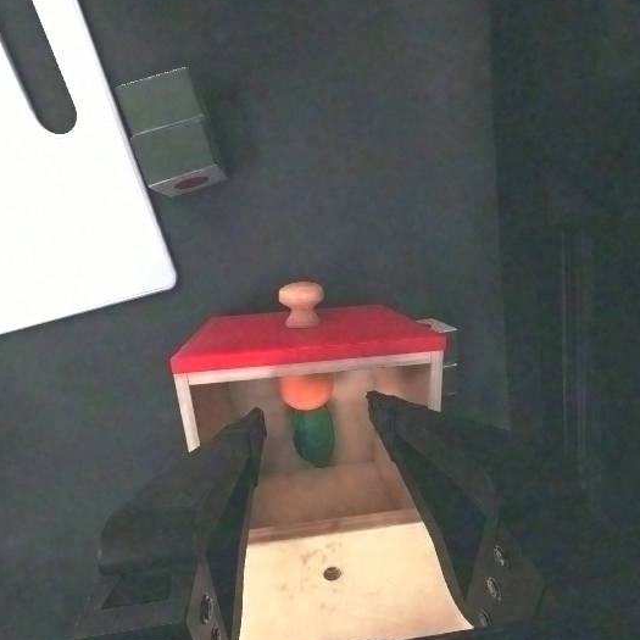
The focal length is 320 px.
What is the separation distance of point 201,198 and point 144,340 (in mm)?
102

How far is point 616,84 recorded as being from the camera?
175mm

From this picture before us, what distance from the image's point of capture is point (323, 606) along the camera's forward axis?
0.14m

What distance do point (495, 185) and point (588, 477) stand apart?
24.7cm

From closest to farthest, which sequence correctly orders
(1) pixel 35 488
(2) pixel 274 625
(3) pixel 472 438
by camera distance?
(3) pixel 472 438, (2) pixel 274 625, (1) pixel 35 488

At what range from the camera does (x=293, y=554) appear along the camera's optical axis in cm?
13.4

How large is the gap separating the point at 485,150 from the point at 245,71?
0.15 metres

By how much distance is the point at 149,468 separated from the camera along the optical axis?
0.761 ft

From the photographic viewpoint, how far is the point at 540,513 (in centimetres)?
6.7

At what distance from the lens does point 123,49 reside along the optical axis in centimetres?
18.3

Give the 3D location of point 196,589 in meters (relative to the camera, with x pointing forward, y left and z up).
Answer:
(0.057, 0.024, -0.052)

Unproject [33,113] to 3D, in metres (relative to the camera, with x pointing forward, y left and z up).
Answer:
(0.178, 0.158, 0.112)

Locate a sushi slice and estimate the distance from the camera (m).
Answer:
(154, 95), 0.158 m

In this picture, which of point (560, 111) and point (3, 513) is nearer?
point (560, 111)

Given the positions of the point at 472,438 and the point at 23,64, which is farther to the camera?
the point at 23,64

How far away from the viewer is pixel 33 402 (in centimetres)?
21.1

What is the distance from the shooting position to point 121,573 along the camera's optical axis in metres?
0.06

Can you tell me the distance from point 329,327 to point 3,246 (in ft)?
0.66
